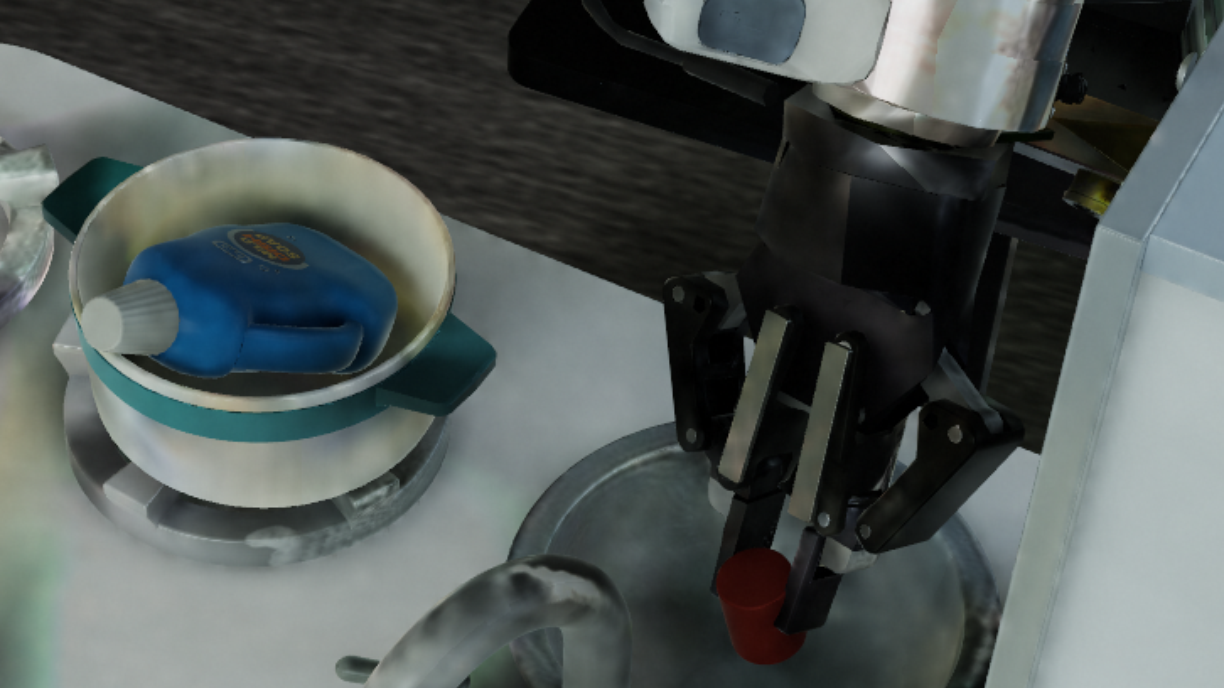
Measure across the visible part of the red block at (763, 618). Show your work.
Actual size ≈ 4.0 cm
Edge pixels: (746, 549), (775, 664)
Size in the image = √((775 - 746)² + (664 - 549)²) = 119 px
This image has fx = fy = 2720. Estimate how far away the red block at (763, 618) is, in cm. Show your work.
Depth = focal length · actual size / size in the image = 2720 · 4.0 / 119 = 91.4 cm
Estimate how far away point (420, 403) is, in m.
0.853
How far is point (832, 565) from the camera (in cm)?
87.9
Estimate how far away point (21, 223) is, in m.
0.992
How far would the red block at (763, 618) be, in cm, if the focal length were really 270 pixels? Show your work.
Depth = focal length · actual size / size in the image = 270 · 4.0 / 119 = 9.1 cm
